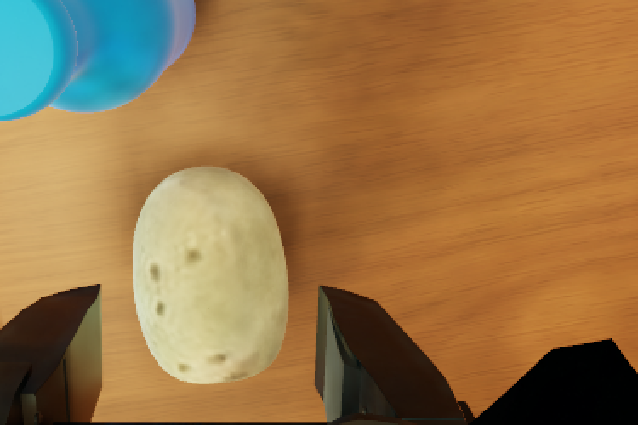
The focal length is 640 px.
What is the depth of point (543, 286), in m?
0.193
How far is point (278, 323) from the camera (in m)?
0.166
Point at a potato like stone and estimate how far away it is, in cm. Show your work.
Location: (184, 232)
Edges: (210, 167), (210, 382)
Size in pixels = 382 - 167 = 215 px
Physical size ≈ 5.6 cm
Distance = focal length · physical size / size in pixels = 640 · 5.6 / 215 = 16.7 cm
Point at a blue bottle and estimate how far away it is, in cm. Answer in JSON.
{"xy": [80, 38], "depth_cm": 8.4}
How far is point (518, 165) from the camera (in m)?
0.184
